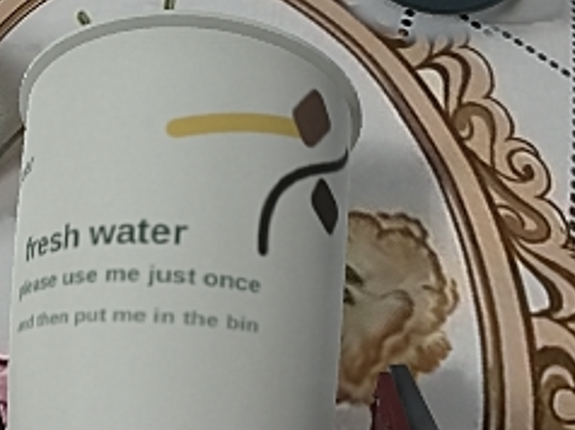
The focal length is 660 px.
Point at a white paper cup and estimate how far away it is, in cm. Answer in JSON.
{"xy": [192, 271], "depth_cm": 9.2}
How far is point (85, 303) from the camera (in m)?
0.091
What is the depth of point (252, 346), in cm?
9.0
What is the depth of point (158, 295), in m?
0.090
